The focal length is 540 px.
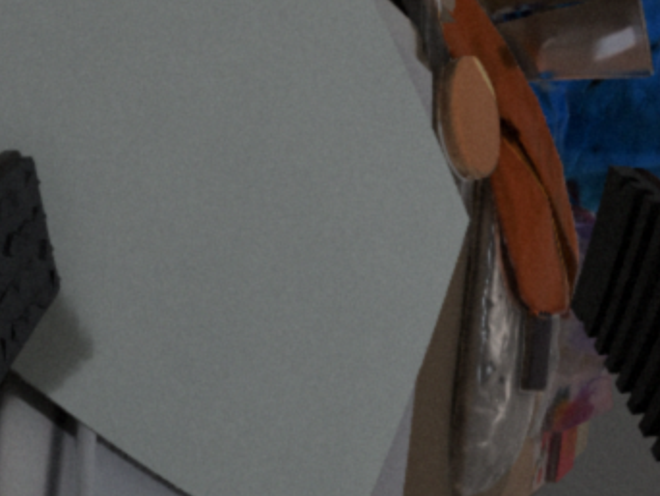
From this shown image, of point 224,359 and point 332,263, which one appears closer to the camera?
point 224,359

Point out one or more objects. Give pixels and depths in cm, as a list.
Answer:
- round tan disc [479, 137]: 37.6 cm
- white square sheet [282, 282]: 16.1 cm

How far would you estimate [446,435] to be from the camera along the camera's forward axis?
384 mm

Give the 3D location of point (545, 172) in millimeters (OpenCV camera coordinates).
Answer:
(198, -68, 470)

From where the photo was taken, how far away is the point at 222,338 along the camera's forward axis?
0.140m

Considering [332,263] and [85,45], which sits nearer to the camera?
[85,45]

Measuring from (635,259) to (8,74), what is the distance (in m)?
0.113

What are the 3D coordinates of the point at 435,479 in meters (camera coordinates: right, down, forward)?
(0.079, 0.170, 0.370)

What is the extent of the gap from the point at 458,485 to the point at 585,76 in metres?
0.388

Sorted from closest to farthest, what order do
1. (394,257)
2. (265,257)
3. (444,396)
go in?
1. (265,257)
2. (394,257)
3. (444,396)

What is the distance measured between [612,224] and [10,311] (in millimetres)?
81

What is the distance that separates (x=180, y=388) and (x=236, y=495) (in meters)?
0.040

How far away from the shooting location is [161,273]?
12.4 cm

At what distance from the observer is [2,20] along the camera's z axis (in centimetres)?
8.9

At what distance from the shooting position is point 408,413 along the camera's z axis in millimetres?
236

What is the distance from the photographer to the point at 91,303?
0.356ft

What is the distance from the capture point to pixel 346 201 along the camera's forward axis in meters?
0.189

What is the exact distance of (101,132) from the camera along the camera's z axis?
110 mm
